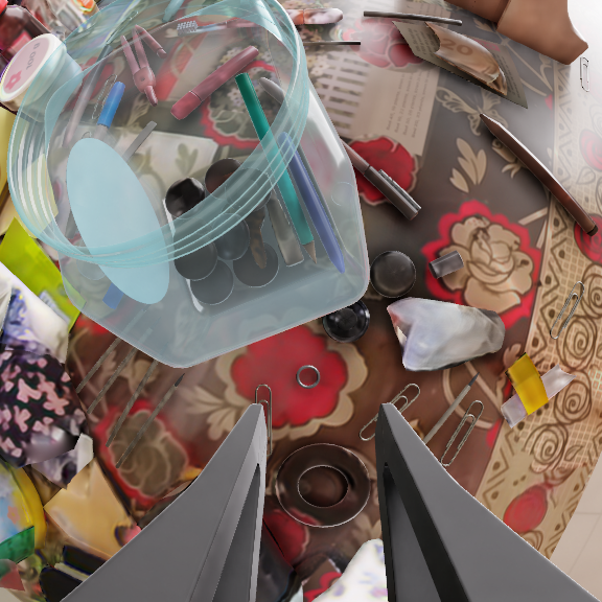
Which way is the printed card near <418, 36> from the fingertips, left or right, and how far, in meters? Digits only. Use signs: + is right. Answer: 0.074
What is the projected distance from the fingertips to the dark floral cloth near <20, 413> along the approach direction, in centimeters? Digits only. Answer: 4.8
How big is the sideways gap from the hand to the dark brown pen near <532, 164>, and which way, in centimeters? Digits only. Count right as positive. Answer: 14.0
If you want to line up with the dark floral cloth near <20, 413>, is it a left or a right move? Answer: left
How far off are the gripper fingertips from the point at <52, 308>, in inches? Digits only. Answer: 8.9
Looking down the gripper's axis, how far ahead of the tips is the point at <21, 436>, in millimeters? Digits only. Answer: 39
